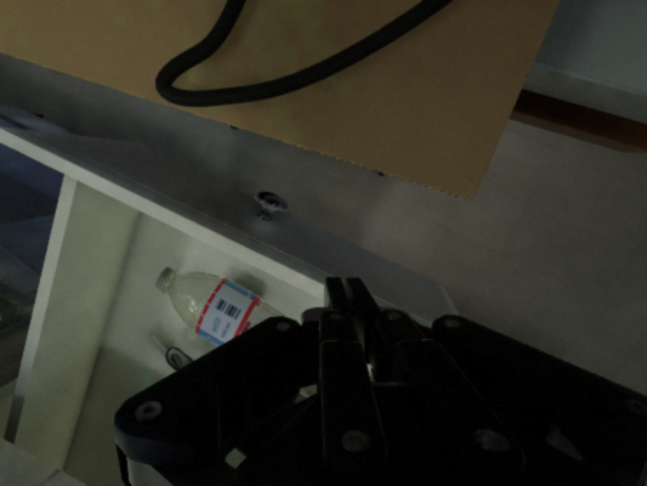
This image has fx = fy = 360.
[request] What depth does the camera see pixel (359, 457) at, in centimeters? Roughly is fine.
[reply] 6cm
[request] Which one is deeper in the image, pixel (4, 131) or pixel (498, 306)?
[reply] pixel (498, 306)
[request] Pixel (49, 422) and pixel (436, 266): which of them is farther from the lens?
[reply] pixel (436, 266)
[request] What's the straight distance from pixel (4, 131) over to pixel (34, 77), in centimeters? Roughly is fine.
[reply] 123cm
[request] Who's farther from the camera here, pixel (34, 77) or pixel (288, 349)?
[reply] pixel (34, 77)
